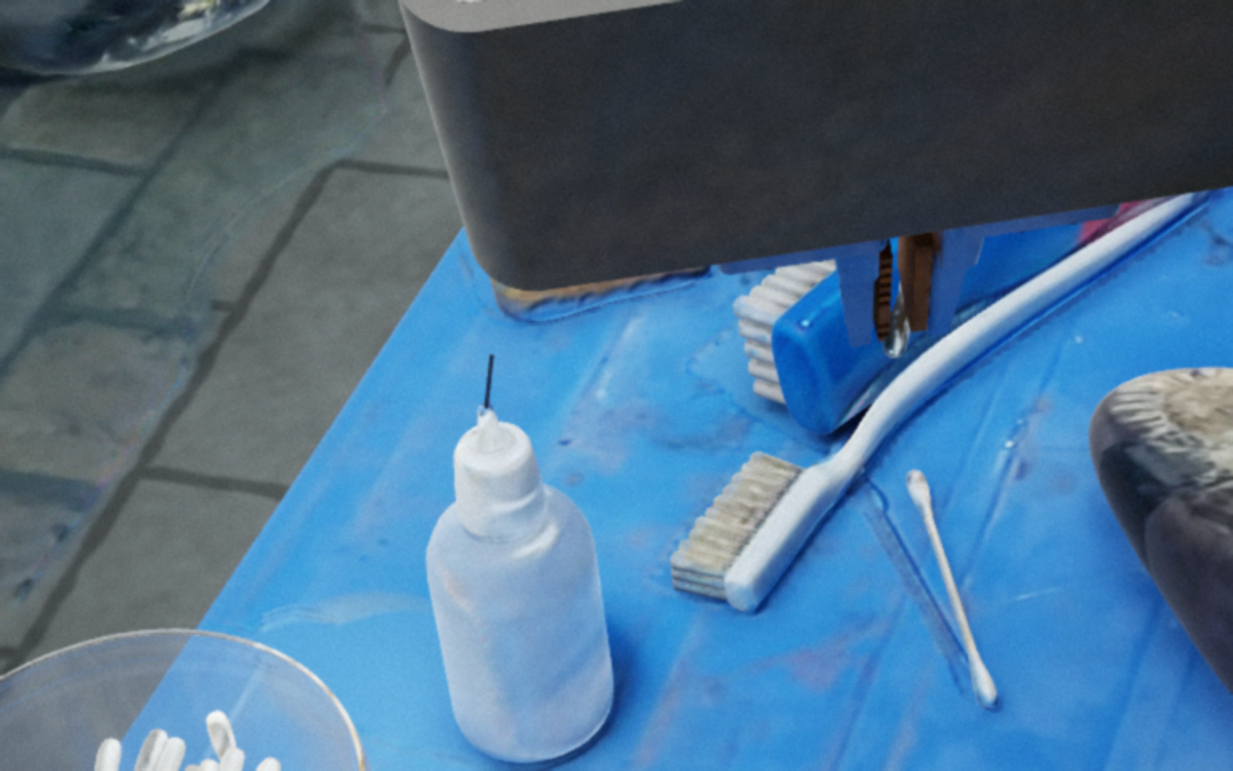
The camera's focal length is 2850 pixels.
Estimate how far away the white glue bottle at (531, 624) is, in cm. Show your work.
Actual size: about 3.4 cm
Endpoints: (440, 642), (603, 610)
Size in pixels = sqrt((603 - 440)^2 + (642 - 610)^2) = 166 px
Depth = focal length * actual size / size in pixels = 2850 * 3.4 / 166 = 58.4 cm
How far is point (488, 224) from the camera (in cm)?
40.8
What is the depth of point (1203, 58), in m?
0.386
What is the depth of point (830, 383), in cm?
63.7
